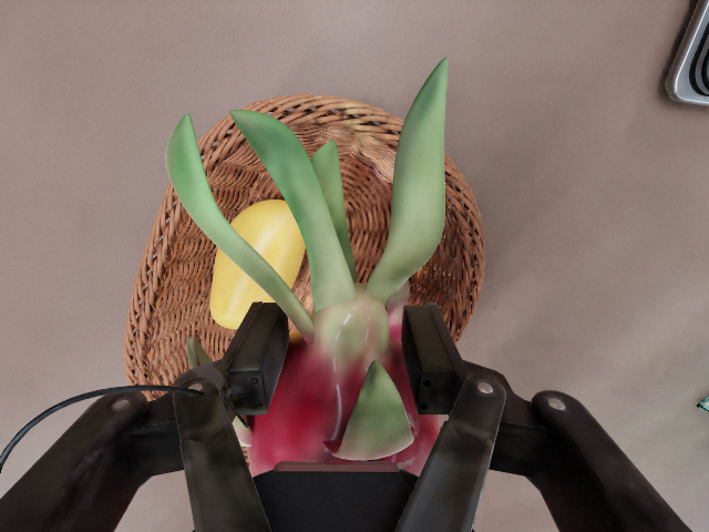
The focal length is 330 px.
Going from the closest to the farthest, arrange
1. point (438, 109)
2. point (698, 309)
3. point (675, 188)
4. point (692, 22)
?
1. point (438, 109)
2. point (692, 22)
3. point (675, 188)
4. point (698, 309)

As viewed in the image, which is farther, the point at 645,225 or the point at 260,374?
the point at 645,225

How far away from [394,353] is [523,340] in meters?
0.26

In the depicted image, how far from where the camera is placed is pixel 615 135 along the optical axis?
27.4cm

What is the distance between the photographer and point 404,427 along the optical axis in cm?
10.5

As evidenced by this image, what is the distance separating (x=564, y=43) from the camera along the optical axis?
0.25 m

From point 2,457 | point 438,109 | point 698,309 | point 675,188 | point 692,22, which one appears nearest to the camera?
point 2,457

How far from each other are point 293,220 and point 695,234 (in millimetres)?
362

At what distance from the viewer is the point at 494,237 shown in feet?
1.00

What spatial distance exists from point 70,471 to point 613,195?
0.38 meters

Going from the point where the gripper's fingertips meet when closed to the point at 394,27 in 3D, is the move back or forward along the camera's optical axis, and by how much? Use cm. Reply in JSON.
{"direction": "forward", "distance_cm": 8.5}

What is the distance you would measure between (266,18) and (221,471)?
291 millimetres

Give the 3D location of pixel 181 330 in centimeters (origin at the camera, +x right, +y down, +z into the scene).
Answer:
(-16.0, 6.0, 30.6)

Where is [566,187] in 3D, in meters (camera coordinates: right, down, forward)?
(0.185, -0.068, 0.289)

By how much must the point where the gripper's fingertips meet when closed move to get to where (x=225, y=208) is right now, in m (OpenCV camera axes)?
(-0.100, -0.070, 0.105)

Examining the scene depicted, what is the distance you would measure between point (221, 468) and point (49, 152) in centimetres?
34.2

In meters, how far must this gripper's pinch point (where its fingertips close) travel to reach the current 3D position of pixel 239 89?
0.21

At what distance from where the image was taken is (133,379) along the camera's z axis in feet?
0.90

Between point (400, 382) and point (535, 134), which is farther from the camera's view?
point (535, 134)

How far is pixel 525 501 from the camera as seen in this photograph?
434 mm

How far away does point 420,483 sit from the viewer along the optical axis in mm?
69

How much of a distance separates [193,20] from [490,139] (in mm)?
248

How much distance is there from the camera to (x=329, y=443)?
12.2cm

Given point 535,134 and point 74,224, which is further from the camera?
point 74,224

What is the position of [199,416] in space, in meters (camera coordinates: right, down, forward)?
(-0.041, 0.040, 0.089)

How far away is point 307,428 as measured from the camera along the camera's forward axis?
130mm

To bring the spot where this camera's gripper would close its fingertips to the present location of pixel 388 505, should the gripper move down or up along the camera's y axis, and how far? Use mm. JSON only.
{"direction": "down", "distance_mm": 27}
